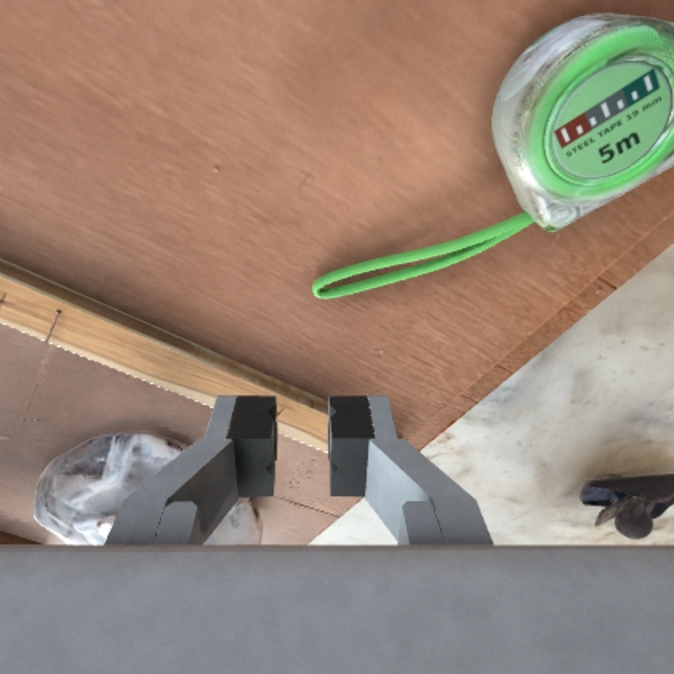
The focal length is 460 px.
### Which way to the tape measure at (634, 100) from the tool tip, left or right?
Right

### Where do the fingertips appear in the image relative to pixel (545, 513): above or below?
Above

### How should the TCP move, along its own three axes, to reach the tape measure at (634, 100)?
Right 110 mm; up 73 mm; forward 69 mm

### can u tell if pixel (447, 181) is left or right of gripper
Right

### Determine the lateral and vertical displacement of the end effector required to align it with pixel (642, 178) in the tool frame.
Right 124 mm; up 46 mm

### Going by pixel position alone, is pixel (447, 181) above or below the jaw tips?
Above

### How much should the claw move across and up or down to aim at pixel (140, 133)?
Left 68 mm; up 59 mm

